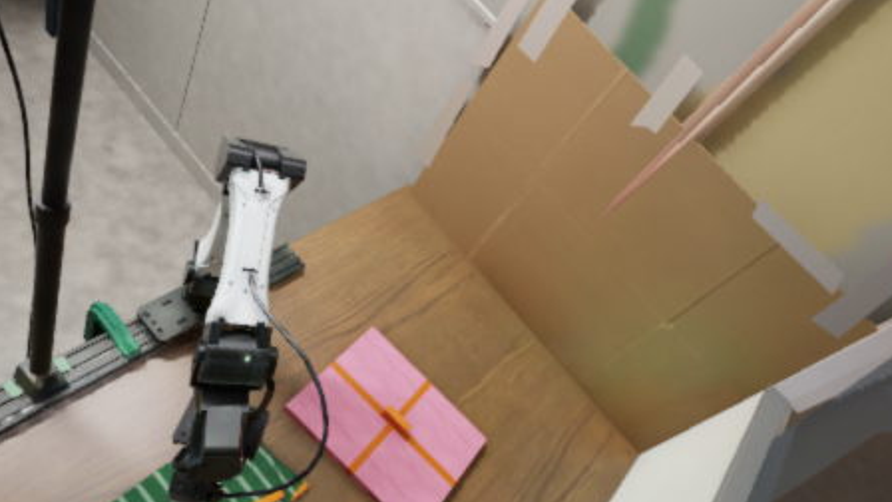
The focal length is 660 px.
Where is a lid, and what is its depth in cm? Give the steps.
Pixel: (389, 405)
Endpoints: (326, 366), (449, 489)
Size in pixels = √((449 - 326)² + (489 - 366)²) = 174 px
Actual size ≈ 30.6 cm
Depth = focal length × actual size / size in pixels = 660 × 30.6 / 174 = 116.1 cm
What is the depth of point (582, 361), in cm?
143.4
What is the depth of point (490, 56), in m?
1.274
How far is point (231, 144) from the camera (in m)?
0.763
